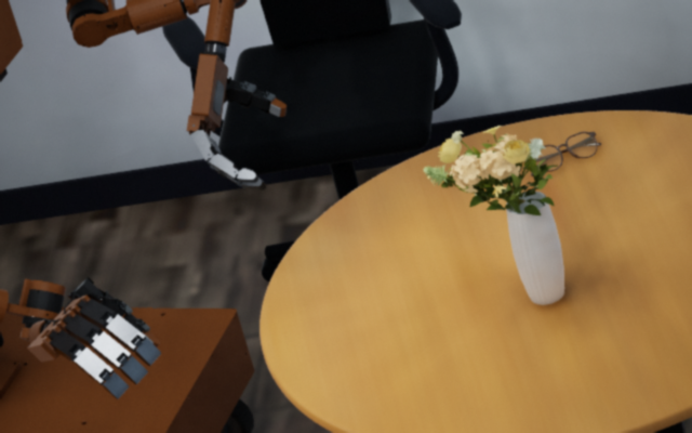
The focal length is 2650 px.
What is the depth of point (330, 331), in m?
4.50
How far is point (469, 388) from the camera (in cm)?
427.5
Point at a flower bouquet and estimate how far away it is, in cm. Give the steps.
Location: (493, 172)
Endpoints: (487, 202), (495, 126)
Apparent size = sqrt((495 - 487)^2 + (202 - 126)^2) = 76 px
Actual size ≈ 12.4 cm
Distance = focal length * actual size / apparent size = 2650 * 12.4 / 76 = 432.4 cm
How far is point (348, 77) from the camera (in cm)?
579.6
